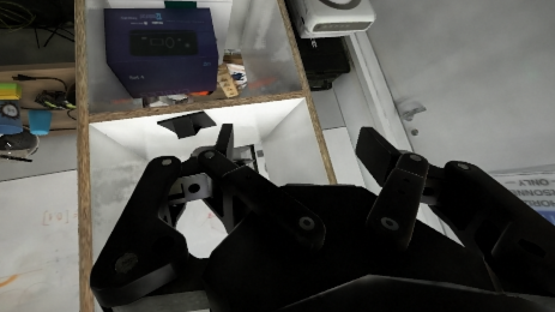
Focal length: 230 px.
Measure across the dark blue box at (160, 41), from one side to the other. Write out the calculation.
True size ≈ 16.9 cm
Opposite edges: (160, 8), (162, 95)
Size in pixels = √((162 − 160)² + (95 − 8)²) = 87 px
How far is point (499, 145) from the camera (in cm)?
97.4
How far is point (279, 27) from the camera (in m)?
0.395
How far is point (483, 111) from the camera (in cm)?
100.8
